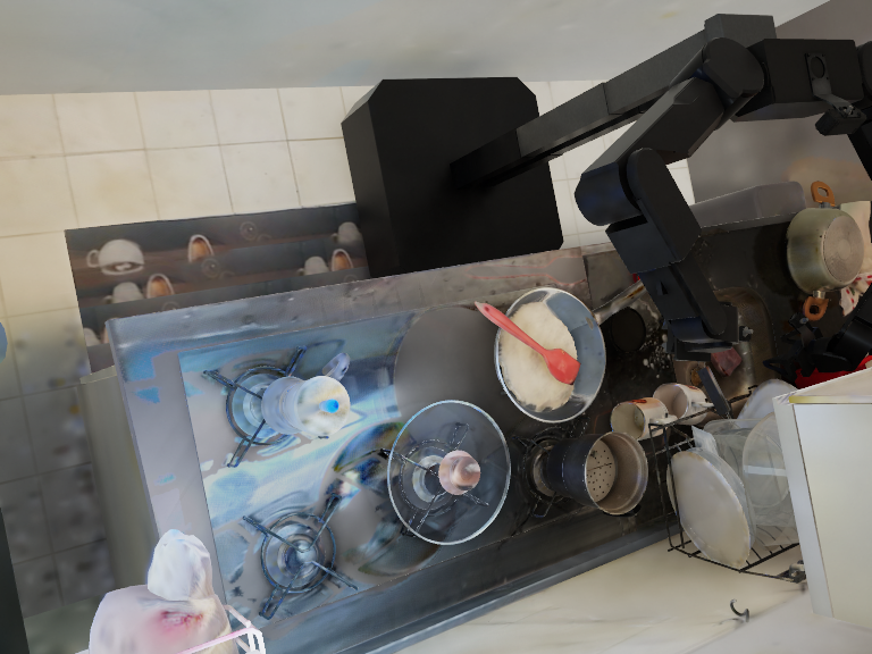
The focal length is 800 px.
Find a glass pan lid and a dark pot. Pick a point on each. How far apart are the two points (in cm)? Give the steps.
Glass pan lid: at (457, 472), depth ≈ 135.0 cm
Dark pot: at (561, 475), depth ≈ 146.5 cm
Offset across the image ≈ 19.6 cm
Depth offset = 146.5 - 135.0 = 11.5 cm
Total distance = sqrt(offset across the image^2 + depth offset^2) = sqrt(19.6^2 + 11.5^2) = 22.7 cm
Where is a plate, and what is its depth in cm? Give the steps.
Position in the image: (719, 541)
Edges: (679, 451), (737, 567)
Apparent span = sqrt((737 - 679)^2 + (567 - 451)^2) = 130 px
Real span ≈ 21.5 cm
Distance = focal length * real span / apparent span = 800 * 21.5 / 130 = 132.3 cm
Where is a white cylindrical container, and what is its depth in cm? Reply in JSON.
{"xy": [320, 404], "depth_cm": 112.8}
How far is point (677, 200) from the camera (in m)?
1.164
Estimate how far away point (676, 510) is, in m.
1.477
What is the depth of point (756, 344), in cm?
201.4
